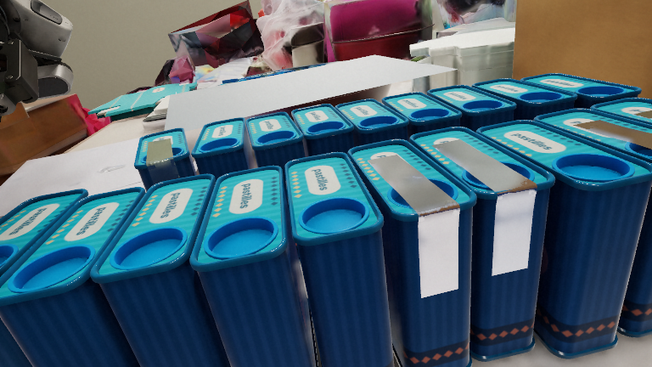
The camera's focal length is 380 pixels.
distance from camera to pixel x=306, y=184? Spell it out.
eighteen centimetres
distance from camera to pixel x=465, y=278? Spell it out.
fifteen centimetres
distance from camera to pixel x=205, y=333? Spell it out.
fifteen centimetres
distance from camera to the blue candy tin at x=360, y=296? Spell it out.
fourteen centimetres
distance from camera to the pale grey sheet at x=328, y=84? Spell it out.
forty-nine centimetres
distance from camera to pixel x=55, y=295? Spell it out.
thirteen centimetres
